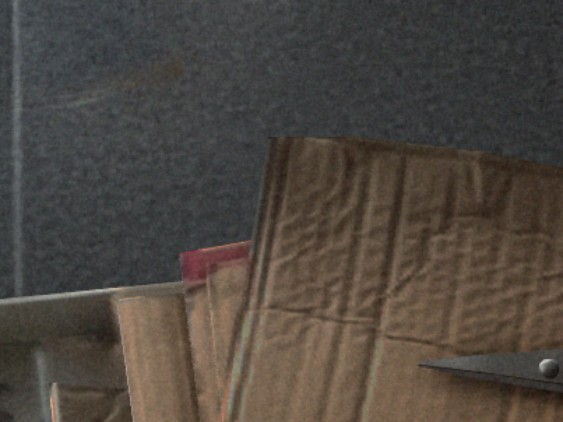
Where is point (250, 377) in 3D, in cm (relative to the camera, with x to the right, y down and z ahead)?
(-1.1, 5.8, 59.9)

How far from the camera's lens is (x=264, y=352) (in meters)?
0.602

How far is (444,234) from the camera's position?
0.607 metres

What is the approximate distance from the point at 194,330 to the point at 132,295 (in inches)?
3.21

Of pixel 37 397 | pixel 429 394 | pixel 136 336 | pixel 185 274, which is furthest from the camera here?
pixel 37 397

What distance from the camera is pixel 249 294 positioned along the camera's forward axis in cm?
61.1

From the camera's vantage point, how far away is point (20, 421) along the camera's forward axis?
72.3 centimetres

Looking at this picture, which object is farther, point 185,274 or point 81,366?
point 81,366

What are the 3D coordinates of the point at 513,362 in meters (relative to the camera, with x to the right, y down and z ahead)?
(0.079, 0.052, 0.583)

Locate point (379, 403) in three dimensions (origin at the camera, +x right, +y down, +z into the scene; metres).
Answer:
(0.034, 0.066, 0.590)

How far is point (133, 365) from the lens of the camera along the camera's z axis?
0.670 m

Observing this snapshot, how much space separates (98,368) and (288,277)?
14.6 cm

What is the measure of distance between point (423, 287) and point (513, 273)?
0.104ft

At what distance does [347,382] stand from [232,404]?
4.0 cm

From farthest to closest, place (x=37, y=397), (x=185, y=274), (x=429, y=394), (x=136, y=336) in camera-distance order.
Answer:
(x=37, y=397), (x=136, y=336), (x=185, y=274), (x=429, y=394)

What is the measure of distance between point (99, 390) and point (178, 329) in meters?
0.046

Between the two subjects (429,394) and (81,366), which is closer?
(429,394)

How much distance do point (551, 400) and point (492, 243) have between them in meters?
0.059

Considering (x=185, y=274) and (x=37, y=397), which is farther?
(x=37, y=397)

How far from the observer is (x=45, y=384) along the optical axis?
727 millimetres

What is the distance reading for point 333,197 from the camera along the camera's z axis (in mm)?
616

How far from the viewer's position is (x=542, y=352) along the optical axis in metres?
0.583

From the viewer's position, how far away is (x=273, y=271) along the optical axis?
61.2 cm
